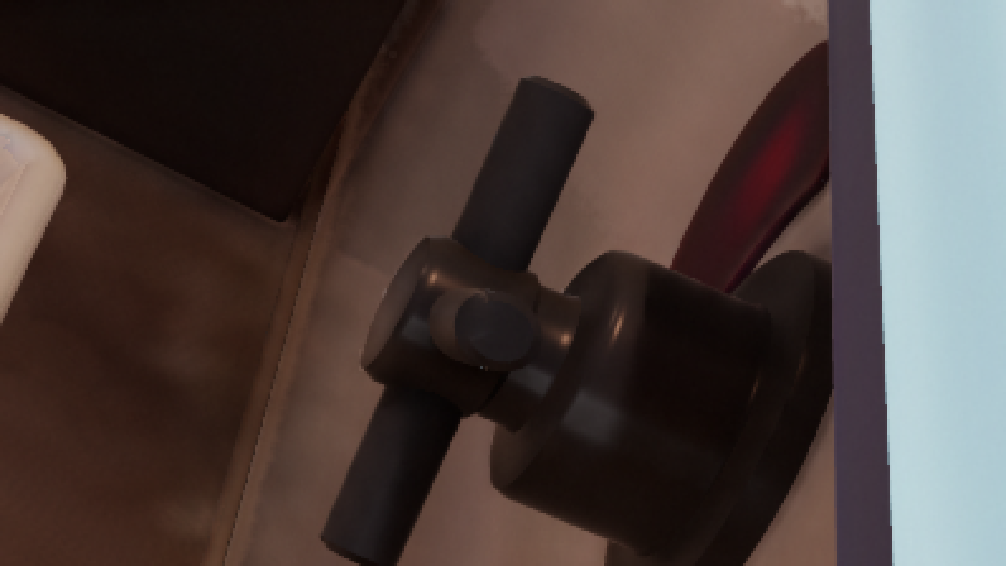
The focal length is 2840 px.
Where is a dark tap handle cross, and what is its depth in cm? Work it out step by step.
Location: (539, 107)
Opposite edges: (485, 260), (562, 86)
Apparent size = √((562 - 485)² + (260 - 86)²) = 190 px
Real size ≈ 2.5 cm
Depth = focal length × real size / apparent size = 2840 × 2.5 / 190 = 37.4 cm
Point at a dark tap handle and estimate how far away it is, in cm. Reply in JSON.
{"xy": [592, 423], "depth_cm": 36.3}
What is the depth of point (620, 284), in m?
0.368
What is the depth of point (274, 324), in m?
0.869
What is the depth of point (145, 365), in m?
0.826
